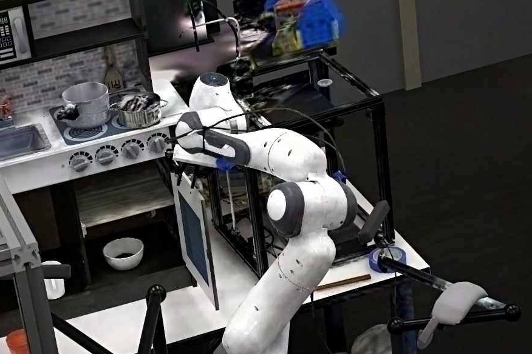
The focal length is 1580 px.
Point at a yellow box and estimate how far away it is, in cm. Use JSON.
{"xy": [281, 43], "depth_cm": 461.1}
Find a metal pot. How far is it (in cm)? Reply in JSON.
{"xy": [138, 105], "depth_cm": 418.0}
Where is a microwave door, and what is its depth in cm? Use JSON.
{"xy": [6, 36], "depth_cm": 413.3}
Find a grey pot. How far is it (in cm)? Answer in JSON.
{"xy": [78, 111], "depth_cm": 419.2}
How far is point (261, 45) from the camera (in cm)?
469.8
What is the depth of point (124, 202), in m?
4.394
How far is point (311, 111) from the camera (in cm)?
437.6
